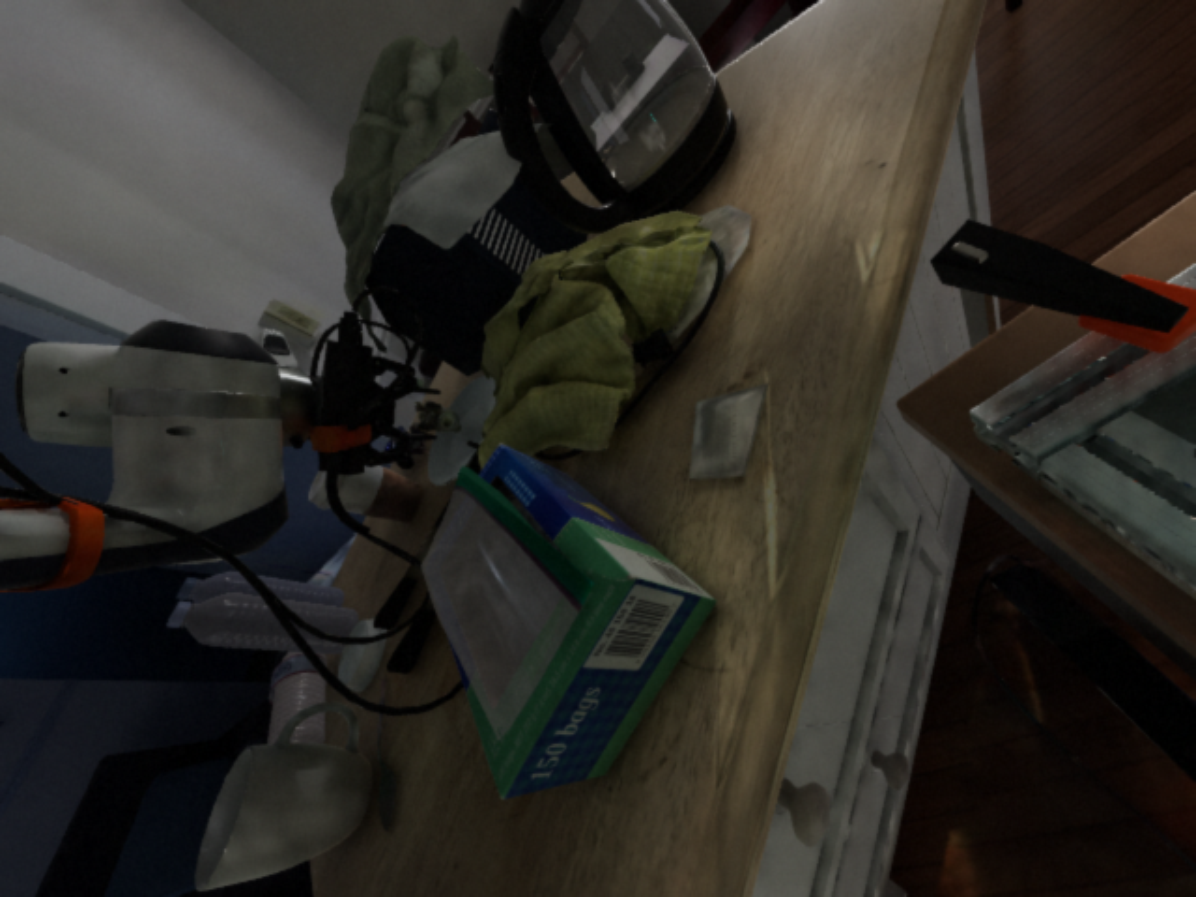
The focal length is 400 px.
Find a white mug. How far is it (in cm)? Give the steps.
Position in the image: (313, 800)
Opposite edges: (248, 745), (306, 861)
Apparent size = sqrt((306 - 248)**2 + (861 - 745)**2) = 130 px
Actual size ~ 11.3 cm
Distance = focal length * actual size / apparent size = 400 * 11.3 / 130 = 34.8 cm
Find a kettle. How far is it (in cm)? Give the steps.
Position in the image: (613, 96)
Opposite edges: (497, 116), (726, 116)
Apparent size = 726 - 497 = 229 px
Actual size ~ 22.3 cm
Distance = focal length * actual size / apparent size = 400 * 22.3 / 229 = 39.0 cm
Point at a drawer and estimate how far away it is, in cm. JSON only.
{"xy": [869, 854], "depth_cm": 45.5}
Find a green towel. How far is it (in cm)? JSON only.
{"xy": [653, 262], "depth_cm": 33.9}
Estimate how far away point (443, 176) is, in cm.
37.0
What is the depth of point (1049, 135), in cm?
105.2
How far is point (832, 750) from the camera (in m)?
0.33
